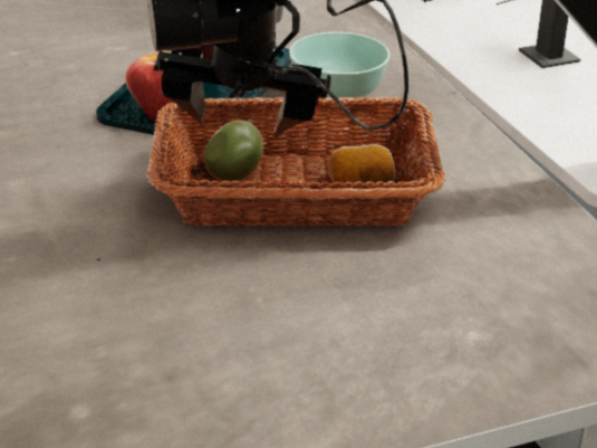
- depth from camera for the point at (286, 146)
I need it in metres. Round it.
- Maybe 1.3 m.
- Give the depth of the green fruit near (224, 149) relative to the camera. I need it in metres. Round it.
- Around 1.2 m.
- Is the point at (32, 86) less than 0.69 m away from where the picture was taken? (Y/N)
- N
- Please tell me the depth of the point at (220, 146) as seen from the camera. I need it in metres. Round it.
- It's 1.2 m away.
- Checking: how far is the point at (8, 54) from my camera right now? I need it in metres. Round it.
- That's 1.5 m.
